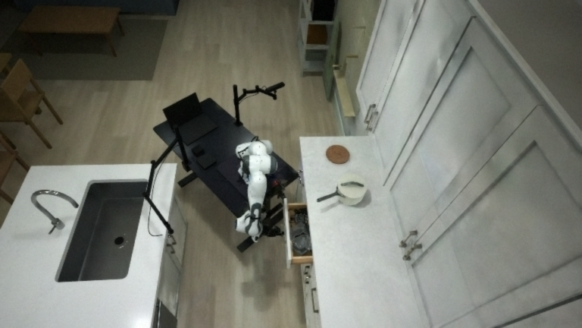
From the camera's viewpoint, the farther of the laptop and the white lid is the laptop.
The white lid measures 0.20 m across.
